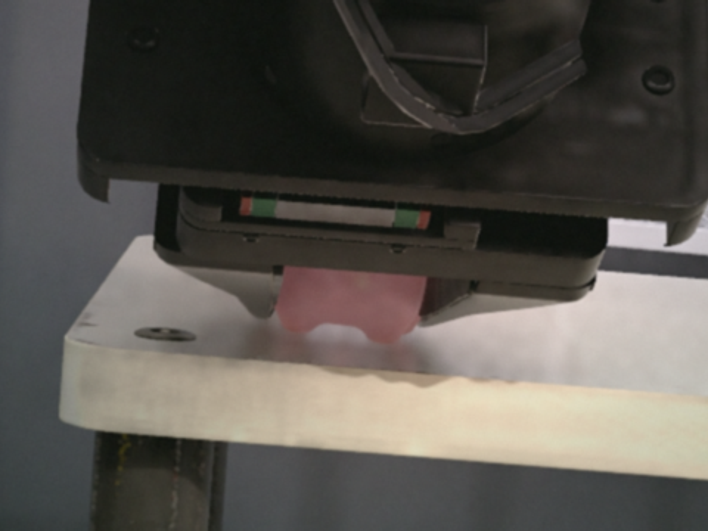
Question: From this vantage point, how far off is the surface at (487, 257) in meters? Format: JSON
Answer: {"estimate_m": 0.438}

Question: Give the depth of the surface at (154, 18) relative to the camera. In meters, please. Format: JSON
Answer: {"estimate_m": 0.431}

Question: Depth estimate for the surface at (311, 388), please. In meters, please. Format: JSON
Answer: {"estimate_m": 0.470}

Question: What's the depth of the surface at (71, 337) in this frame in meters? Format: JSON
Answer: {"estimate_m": 0.478}

